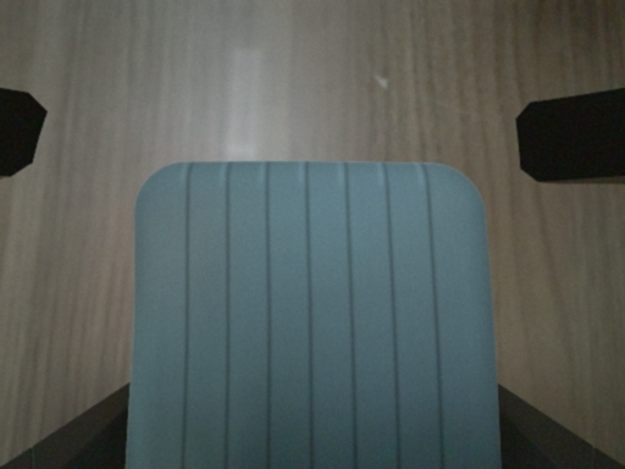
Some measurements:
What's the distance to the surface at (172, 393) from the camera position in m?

0.088 m.

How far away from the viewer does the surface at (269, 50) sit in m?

0.168 m from the camera.

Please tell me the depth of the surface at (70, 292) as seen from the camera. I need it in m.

About 0.153 m.

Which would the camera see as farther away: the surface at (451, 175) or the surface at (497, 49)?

The surface at (497, 49) is more distant.

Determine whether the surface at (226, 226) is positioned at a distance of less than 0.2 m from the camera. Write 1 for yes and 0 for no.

1

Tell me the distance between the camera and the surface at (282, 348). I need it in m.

0.088 m, roughly.

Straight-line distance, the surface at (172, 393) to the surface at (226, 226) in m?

They're about 0.035 m apart.

